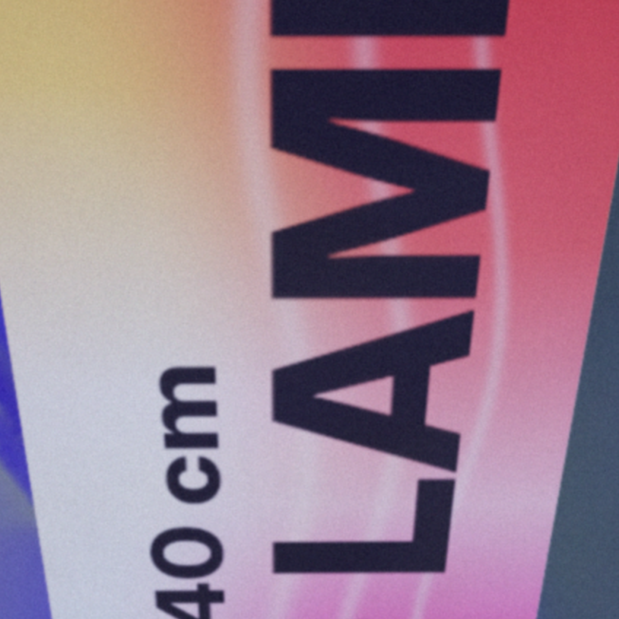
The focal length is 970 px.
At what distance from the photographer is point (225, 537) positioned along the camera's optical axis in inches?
5.52

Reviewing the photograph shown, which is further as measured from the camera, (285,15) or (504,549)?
(504,549)

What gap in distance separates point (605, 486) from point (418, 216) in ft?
0.429

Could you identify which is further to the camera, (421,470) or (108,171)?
(421,470)

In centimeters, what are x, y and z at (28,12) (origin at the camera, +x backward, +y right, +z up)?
(-10.6, -3.1, 3.2)

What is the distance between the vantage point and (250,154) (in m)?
0.114

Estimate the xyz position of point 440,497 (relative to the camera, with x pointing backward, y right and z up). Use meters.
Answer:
(-0.138, 0.019, -0.027)

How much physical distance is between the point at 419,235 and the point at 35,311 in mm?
49

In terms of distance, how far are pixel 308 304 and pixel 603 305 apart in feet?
0.358

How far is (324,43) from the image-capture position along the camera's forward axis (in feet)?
0.358

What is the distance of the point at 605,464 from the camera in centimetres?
22.3

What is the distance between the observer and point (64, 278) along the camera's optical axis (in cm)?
12.1

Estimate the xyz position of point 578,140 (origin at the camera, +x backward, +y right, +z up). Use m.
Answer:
(-0.115, 0.031, 0.020)

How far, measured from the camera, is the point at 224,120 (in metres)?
0.112

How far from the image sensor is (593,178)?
0.117 meters

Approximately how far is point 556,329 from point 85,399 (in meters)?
0.063

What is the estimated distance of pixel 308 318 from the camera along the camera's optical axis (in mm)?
124

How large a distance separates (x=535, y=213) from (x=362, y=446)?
0.128ft

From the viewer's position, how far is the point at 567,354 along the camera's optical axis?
0.420ft

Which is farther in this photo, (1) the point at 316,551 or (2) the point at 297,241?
(1) the point at 316,551

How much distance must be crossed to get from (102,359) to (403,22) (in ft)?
0.184
